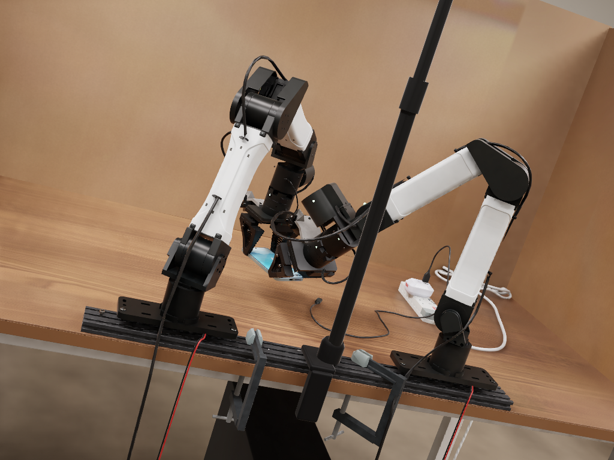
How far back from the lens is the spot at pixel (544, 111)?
Approximately 212 cm.
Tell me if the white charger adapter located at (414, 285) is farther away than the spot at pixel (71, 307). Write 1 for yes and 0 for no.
1
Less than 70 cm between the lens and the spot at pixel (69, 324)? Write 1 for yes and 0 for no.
0
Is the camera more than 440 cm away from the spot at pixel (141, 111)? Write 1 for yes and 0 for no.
0
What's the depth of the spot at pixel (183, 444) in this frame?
Approximately 234 cm.
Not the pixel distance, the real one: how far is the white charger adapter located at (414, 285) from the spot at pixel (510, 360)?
Approximately 29 cm.
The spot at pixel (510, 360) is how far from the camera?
Approximately 170 cm.
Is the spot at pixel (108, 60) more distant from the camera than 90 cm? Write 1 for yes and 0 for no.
1
